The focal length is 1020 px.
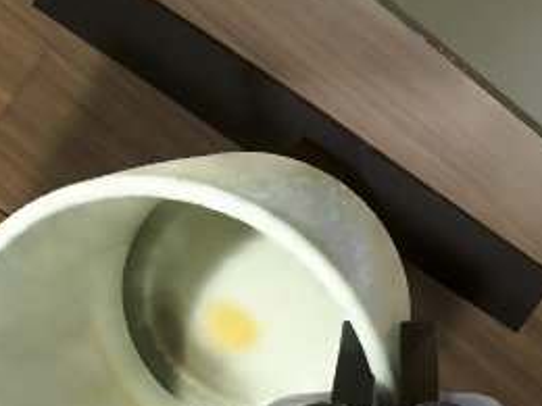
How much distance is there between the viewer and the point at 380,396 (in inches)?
7.12

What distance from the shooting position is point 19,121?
1.317m

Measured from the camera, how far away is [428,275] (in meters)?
1.225

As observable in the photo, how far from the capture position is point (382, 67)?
118.5 centimetres

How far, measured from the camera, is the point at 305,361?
25.3cm

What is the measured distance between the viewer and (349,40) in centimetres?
118.8

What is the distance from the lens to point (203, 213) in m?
0.251

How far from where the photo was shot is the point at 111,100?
128.0 cm
